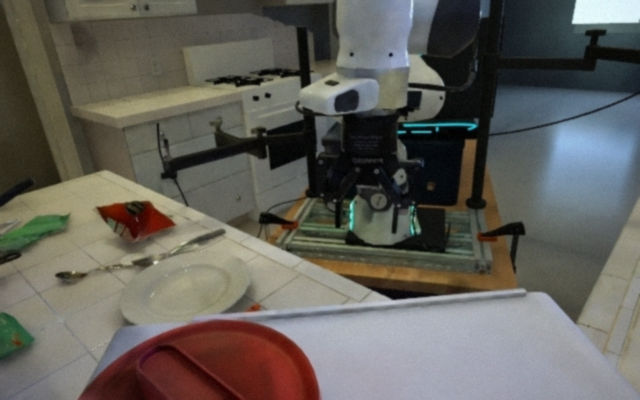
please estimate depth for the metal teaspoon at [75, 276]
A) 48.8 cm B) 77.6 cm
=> B) 77.6 cm
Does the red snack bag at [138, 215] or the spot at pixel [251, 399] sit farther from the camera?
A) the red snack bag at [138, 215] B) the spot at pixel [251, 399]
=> A) the red snack bag at [138, 215]
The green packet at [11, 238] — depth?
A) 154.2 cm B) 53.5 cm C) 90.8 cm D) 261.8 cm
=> C) 90.8 cm
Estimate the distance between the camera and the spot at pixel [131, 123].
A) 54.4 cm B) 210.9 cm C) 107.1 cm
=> B) 210.9 cm
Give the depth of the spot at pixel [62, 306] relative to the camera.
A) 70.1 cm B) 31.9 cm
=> A) 70.1 cm
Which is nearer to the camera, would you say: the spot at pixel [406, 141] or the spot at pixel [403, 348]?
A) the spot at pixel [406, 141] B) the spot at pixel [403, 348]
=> B) the spot at pixel [403, 348]
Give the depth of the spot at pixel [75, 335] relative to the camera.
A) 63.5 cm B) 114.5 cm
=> A) 63.5 cm
